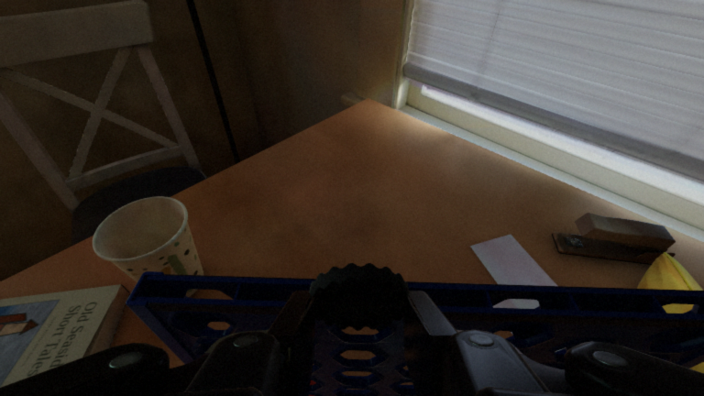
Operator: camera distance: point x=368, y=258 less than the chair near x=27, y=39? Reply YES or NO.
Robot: YES
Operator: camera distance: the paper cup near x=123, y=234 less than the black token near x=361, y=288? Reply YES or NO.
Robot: NO
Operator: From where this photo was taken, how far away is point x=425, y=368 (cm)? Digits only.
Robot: 7.0
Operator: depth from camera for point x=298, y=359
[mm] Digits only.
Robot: 66
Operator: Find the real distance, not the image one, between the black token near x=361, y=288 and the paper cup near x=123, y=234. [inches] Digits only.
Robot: 14.5
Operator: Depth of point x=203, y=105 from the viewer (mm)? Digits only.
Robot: 1196
